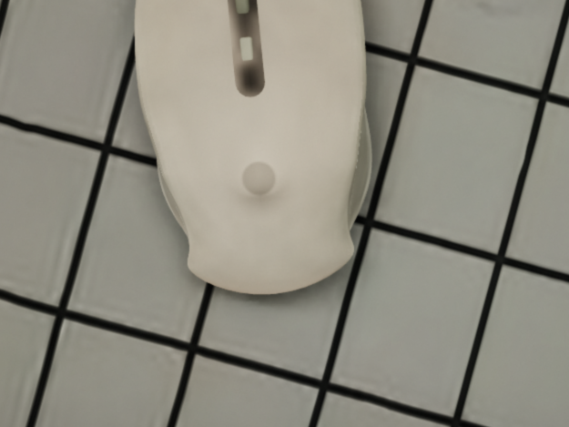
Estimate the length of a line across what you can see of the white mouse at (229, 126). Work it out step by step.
True size ≈ 5.3 cm
Edge pixels: (148, 131), (366, 118)
Size in the image = √((366 - 148)² + (131 - 118)²) = 218 px
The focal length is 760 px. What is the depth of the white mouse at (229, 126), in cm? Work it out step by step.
Depth = focal length × true size / size in the image = 760 × 5.3 / 218 = 18.5 cm
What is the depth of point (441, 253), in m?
0.21
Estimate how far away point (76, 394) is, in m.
0.21
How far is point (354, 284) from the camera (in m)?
0.21
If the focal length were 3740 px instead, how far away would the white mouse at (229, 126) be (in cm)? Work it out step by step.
Depth = focal length × true size / size in the image = 3740 × 5.3 / 218 = 90.9 cm
